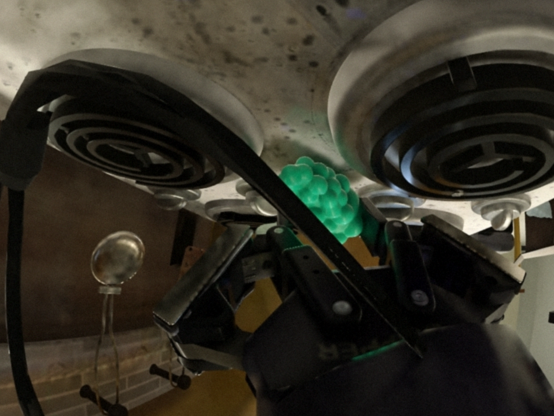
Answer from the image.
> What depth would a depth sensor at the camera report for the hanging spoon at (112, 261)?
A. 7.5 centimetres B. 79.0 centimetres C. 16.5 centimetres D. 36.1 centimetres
C.
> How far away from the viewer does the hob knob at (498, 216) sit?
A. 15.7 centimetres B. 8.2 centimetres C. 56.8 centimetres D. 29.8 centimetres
A.
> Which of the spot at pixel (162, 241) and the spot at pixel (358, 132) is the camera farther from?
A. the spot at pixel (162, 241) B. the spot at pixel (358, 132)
A.
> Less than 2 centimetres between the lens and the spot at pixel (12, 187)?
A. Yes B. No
B.
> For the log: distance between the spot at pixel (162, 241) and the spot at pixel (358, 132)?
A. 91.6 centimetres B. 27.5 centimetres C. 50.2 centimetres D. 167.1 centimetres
B.
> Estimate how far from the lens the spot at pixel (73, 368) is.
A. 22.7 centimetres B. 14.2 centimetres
B.
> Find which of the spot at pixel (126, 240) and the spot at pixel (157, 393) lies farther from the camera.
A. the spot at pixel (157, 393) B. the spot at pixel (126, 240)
A.
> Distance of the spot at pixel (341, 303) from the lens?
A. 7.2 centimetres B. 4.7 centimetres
A.
